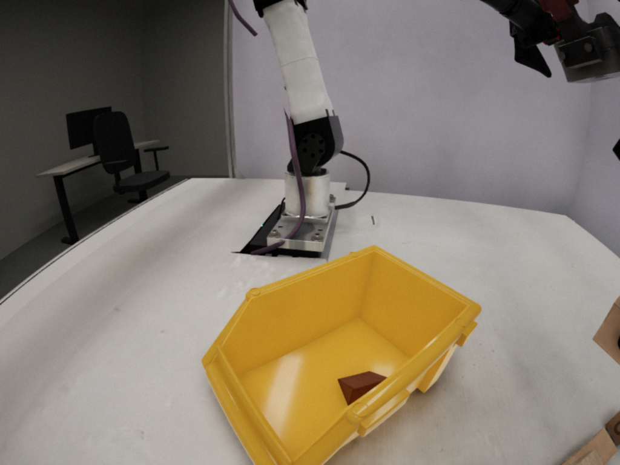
lens-to-surface at (x=229, y=149) distance (m)	0.750
the surface at (x=562, y=387) or the surface at (x=93, y=317) nearer camera	surface at (x=562, y=387)
estimated depth of the surface at (x=431, y=181) (m)	0.683
the surface at (x=307, y=191) z-depth (m)	0.405
the yellow plastic bin at (x=374, y=323) camera range (m)	0.253
